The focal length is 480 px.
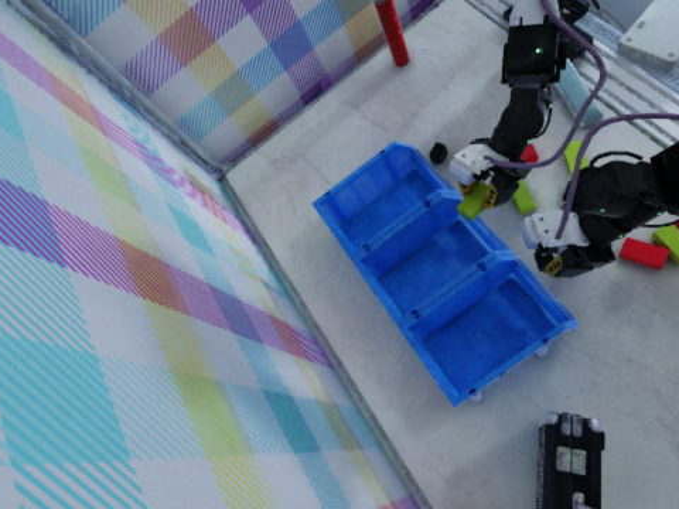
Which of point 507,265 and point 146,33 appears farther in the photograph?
point 146,33

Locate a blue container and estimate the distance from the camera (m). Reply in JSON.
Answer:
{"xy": [456, 252], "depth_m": 0.919}

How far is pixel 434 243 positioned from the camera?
0.939 metres

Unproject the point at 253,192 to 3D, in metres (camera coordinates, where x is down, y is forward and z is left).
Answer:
(-0.146, 1.138, 0.204)

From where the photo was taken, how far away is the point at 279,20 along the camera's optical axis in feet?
3.412

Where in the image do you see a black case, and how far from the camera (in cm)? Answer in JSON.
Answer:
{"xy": [567, 474], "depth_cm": 55.9}

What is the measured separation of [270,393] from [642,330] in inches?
23.71

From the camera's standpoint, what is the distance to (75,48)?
0.839 m

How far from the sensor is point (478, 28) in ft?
3.573

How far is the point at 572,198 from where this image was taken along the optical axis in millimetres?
589

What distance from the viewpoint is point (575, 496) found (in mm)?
547

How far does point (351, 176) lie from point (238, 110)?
40.4 cm

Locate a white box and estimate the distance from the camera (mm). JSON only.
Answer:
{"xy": [662, 20], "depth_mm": 914}

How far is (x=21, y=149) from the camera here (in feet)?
1.538

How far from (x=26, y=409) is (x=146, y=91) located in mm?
871

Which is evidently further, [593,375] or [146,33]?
[146,33]

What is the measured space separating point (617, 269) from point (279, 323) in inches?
23.24

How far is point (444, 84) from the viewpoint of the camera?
1.067 metres

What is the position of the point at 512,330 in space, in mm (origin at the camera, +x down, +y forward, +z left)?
(132, 836, -302)

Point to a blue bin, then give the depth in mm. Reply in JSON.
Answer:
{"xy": [474, 355], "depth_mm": 842}

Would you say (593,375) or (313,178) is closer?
(593,375)
